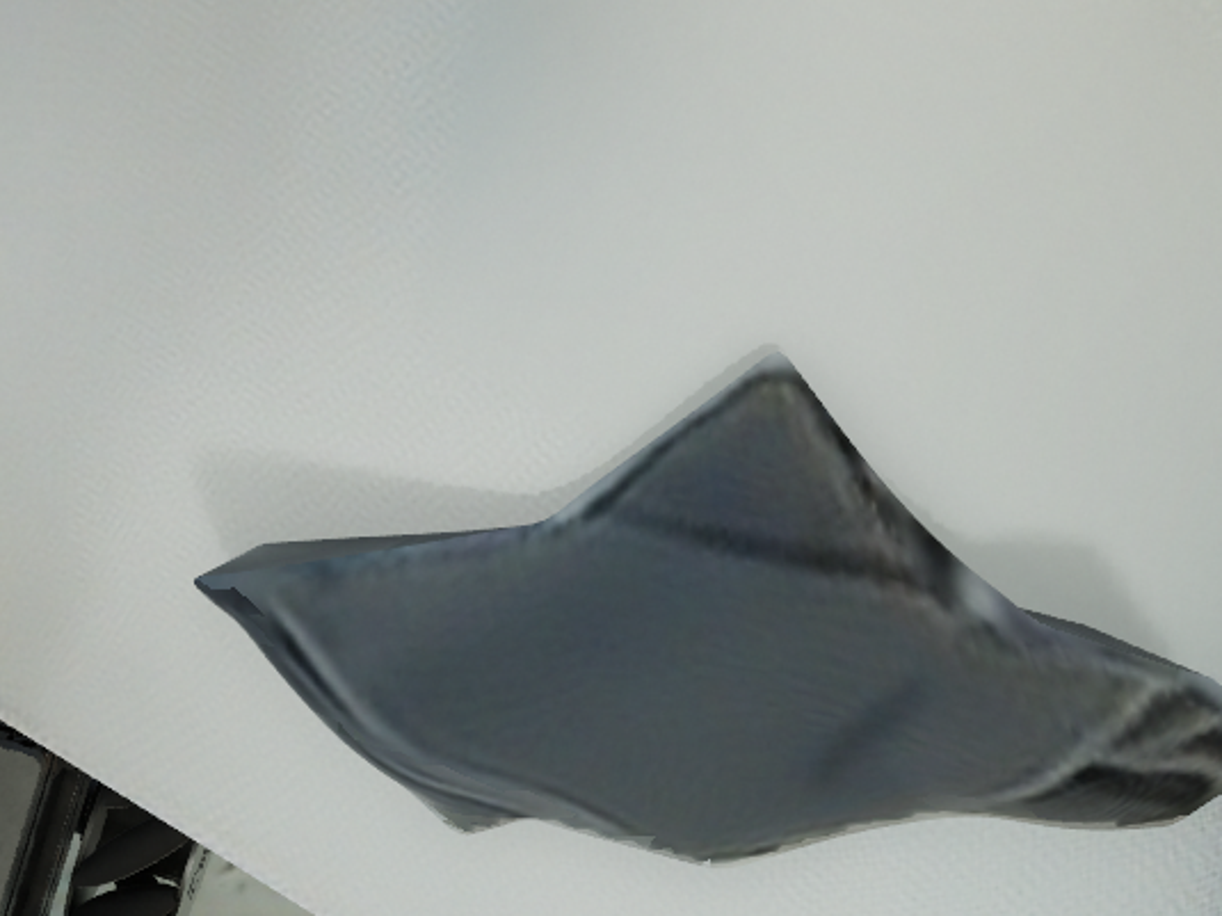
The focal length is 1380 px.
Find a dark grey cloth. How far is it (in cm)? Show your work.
Pixel: (834, 686)
Opposite edges: (687, 416), (729, 867)
Size in the image = sqrt((729 - 687)**2 + (867 - 416)**2) = 453 px
Physical size ~ 8.7 cm
Distance from the camera = focal length * physical size / size in the image = 1380 * 8.7 / 453 = 26.5 cm
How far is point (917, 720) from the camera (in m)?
0.24
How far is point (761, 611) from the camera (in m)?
0.25
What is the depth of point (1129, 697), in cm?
23.6
